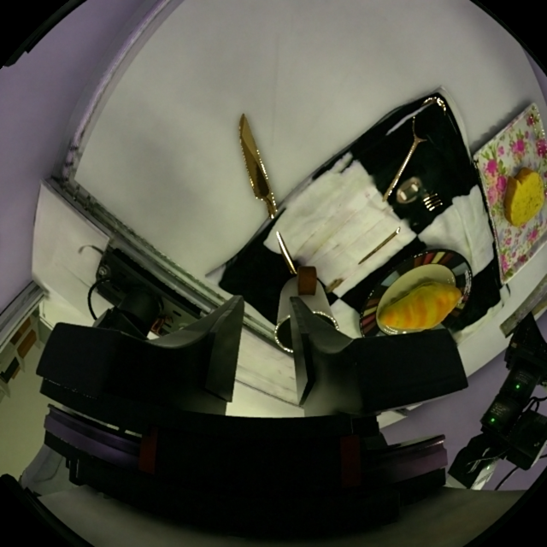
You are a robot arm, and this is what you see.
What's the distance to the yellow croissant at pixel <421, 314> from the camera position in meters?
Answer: 0.306 m
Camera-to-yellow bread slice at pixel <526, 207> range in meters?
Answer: 0.216 m
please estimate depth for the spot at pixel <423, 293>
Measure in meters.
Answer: 0.307 m
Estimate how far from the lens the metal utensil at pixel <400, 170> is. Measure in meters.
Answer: 0.238 m
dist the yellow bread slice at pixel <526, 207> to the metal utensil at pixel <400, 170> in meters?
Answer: 0.268 m
